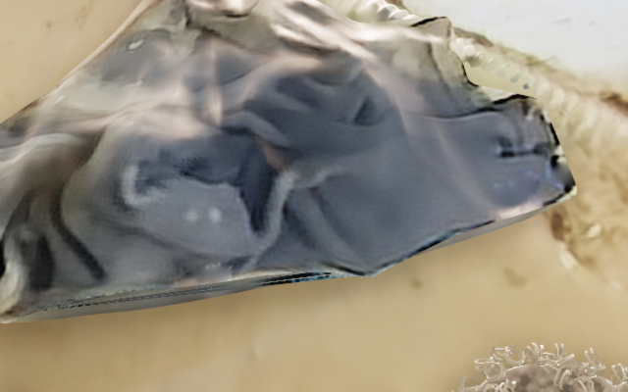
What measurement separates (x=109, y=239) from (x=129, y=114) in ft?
0.18

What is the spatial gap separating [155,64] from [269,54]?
1.81 inches

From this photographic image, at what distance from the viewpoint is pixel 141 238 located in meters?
0.23

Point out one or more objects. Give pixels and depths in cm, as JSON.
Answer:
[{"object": "dark grey rag", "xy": [247, 176], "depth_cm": 24.6}]

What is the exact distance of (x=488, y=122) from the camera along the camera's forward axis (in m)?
0.26

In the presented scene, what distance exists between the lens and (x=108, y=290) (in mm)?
226

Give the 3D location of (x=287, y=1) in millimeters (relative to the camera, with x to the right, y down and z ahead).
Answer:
(-11, -79, 301)

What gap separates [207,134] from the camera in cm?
25.6

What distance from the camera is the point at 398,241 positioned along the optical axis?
0.24 m

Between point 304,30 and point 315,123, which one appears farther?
point 304,30

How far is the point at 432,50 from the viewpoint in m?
0.28

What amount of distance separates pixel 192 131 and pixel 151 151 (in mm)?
17

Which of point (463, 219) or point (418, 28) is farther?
point (418, 28)

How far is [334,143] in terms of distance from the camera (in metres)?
0.26

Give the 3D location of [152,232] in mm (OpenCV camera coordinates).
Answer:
(-51, 12, 234)

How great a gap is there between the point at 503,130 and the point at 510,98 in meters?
0.01

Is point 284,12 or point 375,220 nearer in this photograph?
point 375,220

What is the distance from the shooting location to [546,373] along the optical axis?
0.709ft
